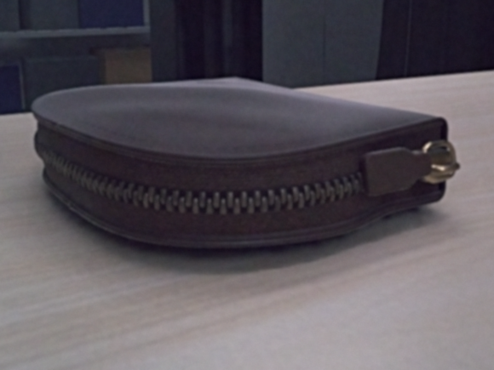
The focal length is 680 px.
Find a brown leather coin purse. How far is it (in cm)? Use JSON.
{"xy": [160, 156], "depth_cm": 13.9}
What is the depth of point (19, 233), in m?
0.168
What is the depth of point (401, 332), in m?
0.120
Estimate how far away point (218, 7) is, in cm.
71.1
